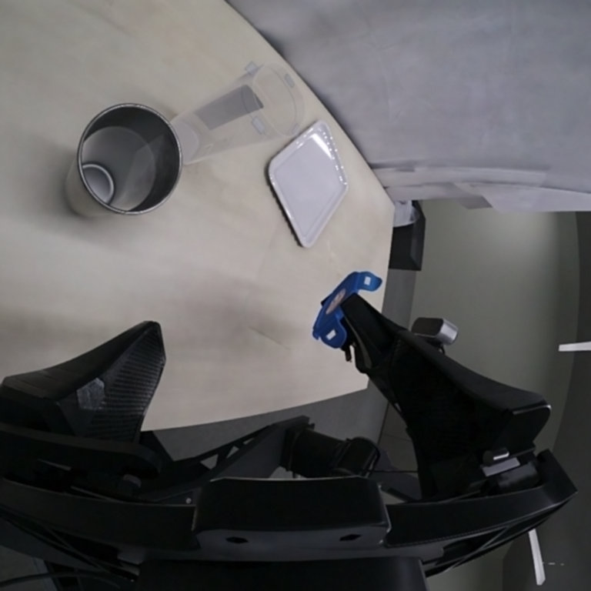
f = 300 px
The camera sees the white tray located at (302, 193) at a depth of five hundred fifty-seven millimetres.
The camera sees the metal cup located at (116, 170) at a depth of one hundred ninety-seven millimetres.
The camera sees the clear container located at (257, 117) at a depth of two hundred twenty-one millimetres.
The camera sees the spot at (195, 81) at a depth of three hundred twenty-four millimetres.
